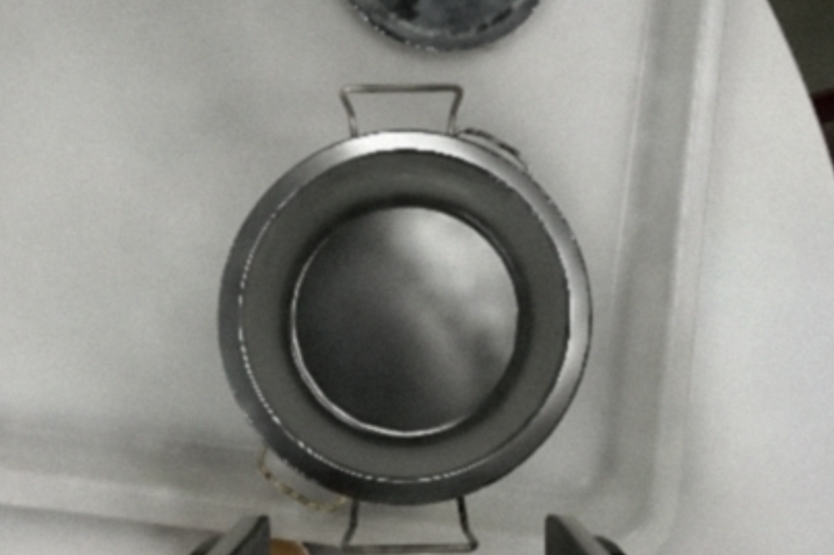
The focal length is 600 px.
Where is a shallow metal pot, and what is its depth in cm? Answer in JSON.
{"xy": [422, 260], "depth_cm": 20.6}
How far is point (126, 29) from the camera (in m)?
0.253
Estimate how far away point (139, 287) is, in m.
0.245
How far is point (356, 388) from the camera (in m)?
0.199
